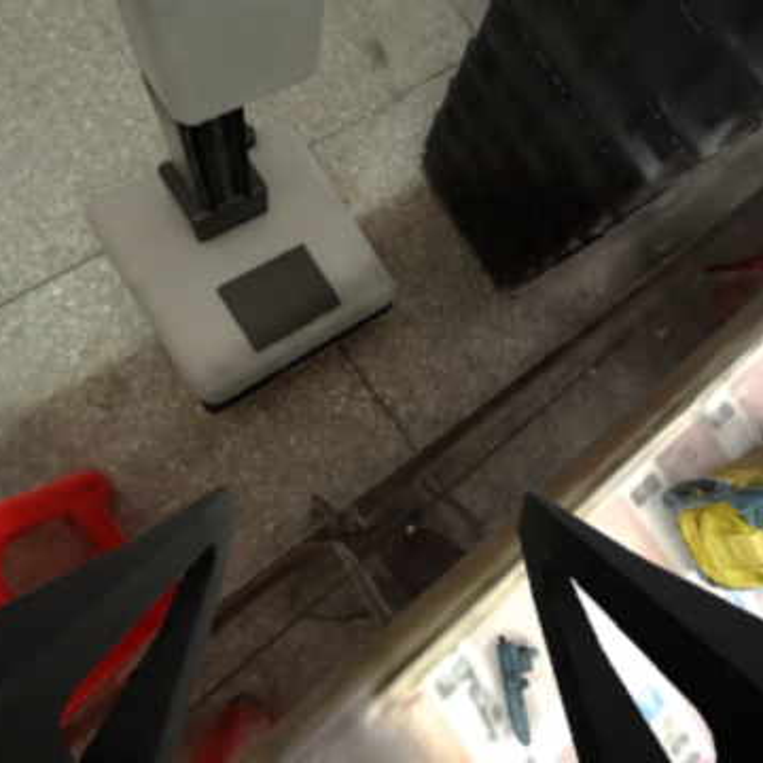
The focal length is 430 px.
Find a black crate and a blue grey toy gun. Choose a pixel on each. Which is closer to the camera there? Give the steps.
Black crate: at (528, 98), depth ≈ 77.7 cm
Blue grey toy gun: at (516, 708), depth ≈ 26.2 cm
Compare the depths: 26.2 < 77.7
Answer: blue grey toy gun
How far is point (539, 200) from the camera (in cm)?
87.7
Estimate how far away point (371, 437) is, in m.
1.031
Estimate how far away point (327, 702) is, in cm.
30.5
